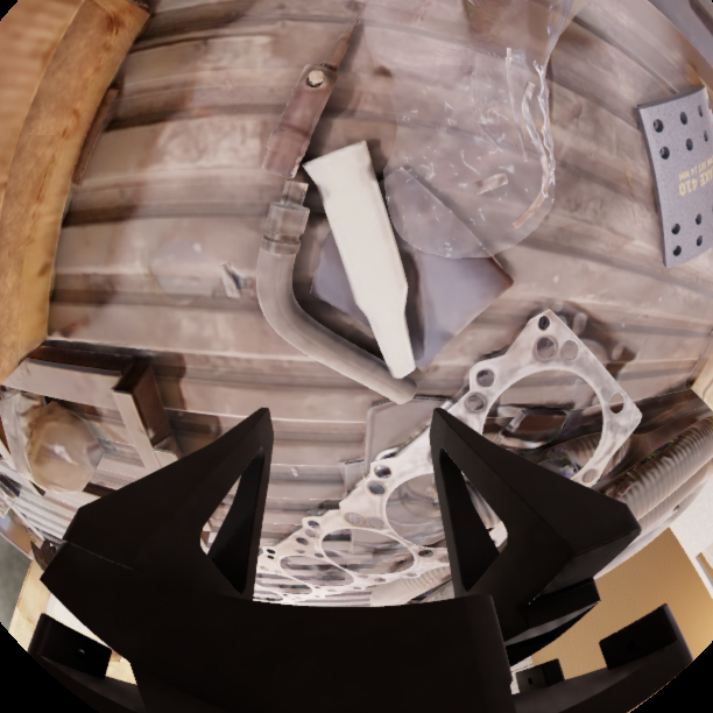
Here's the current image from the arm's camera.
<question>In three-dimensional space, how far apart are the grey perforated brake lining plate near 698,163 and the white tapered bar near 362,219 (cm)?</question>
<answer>38.8 cm</answer>
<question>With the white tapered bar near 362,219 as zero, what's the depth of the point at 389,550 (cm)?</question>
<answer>36.2 cm</answer>
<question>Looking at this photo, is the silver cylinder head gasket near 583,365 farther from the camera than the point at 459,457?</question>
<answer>yes</answer>
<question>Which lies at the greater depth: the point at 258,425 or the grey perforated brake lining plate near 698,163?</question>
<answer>the grey perforated brake lining plate near 698,163</answer>
